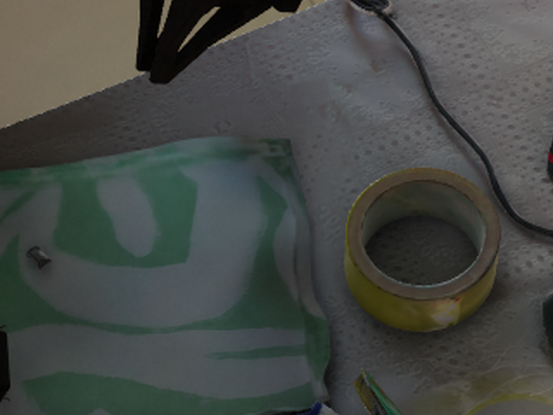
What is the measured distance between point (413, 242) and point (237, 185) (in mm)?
128

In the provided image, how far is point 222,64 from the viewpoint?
157.7 cm

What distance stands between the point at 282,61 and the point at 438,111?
118mm

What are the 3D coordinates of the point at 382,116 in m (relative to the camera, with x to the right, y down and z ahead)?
(0.074, -0.063, 1.545)

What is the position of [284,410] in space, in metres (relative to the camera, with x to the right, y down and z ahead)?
(0.005, 0.131, 1.422)

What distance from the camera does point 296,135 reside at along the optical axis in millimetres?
1541

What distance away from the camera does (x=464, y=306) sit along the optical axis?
1440 millimetres

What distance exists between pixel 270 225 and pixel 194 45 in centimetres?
27.5

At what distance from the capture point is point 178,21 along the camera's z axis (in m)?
1.212

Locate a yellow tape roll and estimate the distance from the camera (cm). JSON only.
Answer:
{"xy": [412, 310], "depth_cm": 143.0}

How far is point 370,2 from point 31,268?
0.319 metres

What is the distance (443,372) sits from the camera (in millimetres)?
1435

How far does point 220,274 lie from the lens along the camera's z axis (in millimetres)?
1482

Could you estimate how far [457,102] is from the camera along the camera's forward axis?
1548 millimetres

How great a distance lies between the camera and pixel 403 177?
1468 mm
